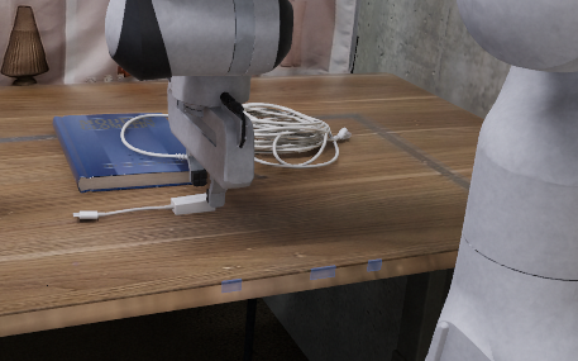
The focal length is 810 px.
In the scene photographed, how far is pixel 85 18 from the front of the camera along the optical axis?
1.392 meters

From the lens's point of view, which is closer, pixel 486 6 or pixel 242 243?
pixel 486 6

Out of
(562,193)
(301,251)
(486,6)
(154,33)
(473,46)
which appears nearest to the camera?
(486,6)

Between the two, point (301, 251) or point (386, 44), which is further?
point (386, 44)

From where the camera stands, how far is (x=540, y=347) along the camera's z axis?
543mm

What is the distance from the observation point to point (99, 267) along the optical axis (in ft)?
2.688

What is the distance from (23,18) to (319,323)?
3.710 feet

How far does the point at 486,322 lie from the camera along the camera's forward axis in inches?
22.36

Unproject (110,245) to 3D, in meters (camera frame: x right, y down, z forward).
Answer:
(-0.191, 0.069, 0.867)

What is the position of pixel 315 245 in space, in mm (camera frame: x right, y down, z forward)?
(29, 72, 909)

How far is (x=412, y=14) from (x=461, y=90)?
0.213 metres

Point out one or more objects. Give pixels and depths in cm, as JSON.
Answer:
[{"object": "white connector", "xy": [181, 203], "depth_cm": 94.8}]

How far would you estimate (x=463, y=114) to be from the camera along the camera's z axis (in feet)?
4.705

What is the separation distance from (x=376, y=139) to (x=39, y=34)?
596 mm

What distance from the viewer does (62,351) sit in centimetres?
213.2

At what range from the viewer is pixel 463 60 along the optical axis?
1.465 meters

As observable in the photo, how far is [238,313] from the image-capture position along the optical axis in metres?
2.382

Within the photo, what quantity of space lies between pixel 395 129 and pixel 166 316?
1.234 m
